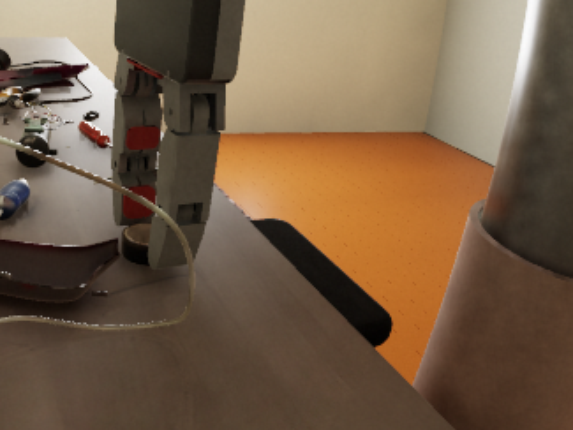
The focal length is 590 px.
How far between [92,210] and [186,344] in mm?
231

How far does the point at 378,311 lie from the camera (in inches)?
41.36

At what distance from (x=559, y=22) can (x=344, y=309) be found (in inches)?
30.30

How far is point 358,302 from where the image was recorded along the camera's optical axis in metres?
1.069

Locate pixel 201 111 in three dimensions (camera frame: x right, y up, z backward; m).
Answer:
(-0.059, 0.073, -0.410)

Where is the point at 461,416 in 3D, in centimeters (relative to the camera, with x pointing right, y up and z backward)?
(13.3, -14.9, -41.2)

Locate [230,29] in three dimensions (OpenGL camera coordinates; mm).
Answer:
(-36, 126, -384)

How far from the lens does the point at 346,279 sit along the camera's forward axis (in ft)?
3.744

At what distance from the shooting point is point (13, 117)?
0.816 metres

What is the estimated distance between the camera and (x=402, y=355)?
1693mm

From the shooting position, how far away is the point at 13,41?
1439mm

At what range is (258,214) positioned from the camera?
2462 mm

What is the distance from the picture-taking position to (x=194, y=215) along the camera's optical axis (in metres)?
0.461

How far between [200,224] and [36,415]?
19.8 centimetres

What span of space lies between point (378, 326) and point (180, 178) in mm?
672

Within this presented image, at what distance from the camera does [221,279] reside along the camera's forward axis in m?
0.498

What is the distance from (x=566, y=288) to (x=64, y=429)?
12.31 inches
